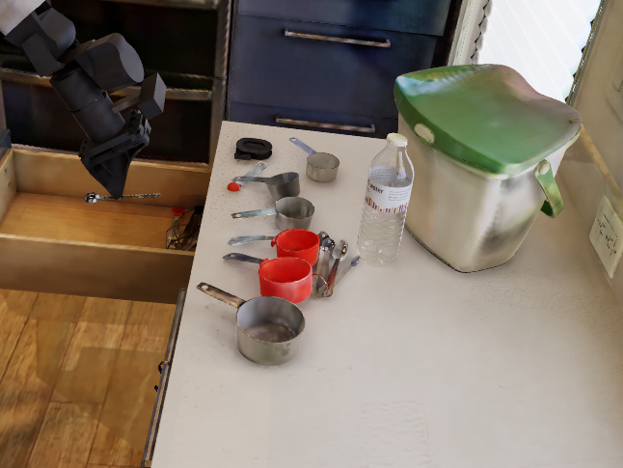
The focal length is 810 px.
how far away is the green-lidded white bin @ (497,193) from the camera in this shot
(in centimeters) 108.7 cm
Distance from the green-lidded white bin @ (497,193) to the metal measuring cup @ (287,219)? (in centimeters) 31.2 cm
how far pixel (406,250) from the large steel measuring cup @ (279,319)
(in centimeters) 27.5 cm
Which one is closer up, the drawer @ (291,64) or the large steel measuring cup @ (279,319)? the large steel measuring cup
